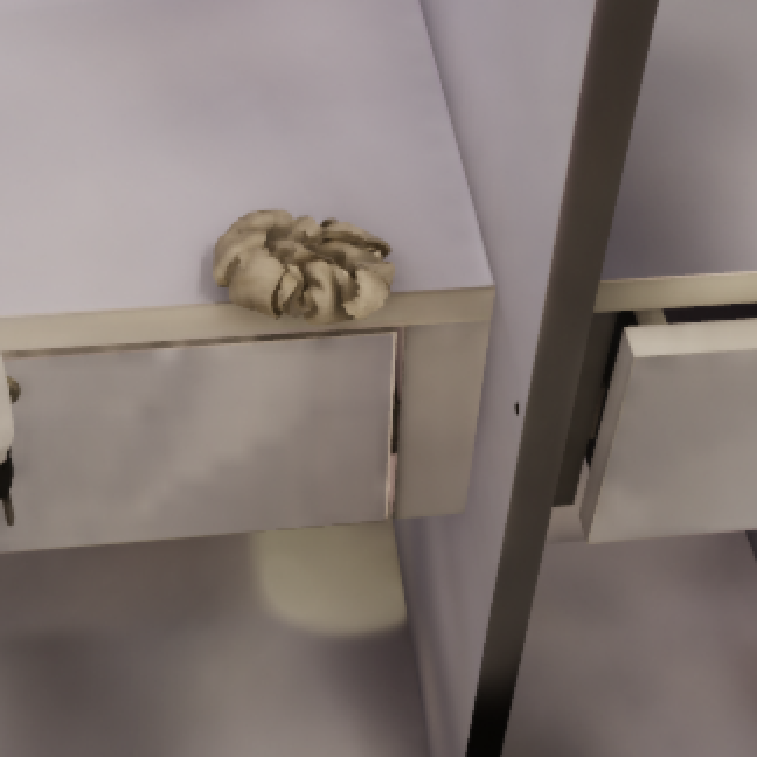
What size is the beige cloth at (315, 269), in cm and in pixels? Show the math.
Physical size ≈ 8.6 cm
Edges: (215, 255), (392, 281)
Apparent size = √((392 - 215)² + (281 - 255)²) = 179 px
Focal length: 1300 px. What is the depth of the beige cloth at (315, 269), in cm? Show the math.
Distance = focal length · physical size / apparent size = 1300 · 8.6 / 179 = 62.5 cm
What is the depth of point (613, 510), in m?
0.767
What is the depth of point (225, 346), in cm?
65.9
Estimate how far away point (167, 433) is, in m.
0.703
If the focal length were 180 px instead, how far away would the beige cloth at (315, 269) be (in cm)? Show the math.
Distance = focal length · physical size / apparent size = 180 · 8.6 / 179 = 8.6 cm
